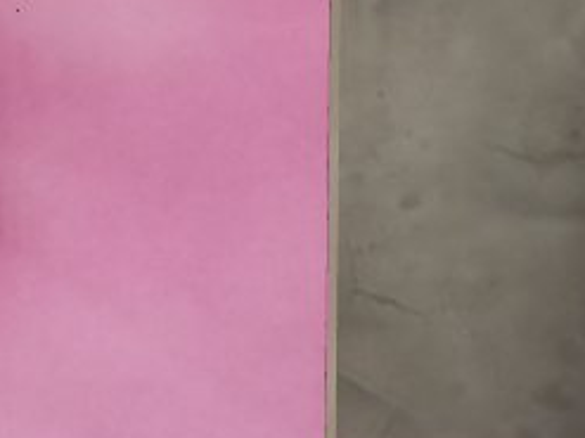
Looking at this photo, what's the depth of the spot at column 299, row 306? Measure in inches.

8.0 in.

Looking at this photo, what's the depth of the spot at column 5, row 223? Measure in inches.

8.3 in.

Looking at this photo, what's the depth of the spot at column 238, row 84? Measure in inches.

8.0 in.

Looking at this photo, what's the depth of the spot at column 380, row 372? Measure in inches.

37.4 in.

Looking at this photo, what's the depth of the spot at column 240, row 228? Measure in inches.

8.0 in.

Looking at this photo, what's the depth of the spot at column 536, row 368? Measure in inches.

36.8 in.

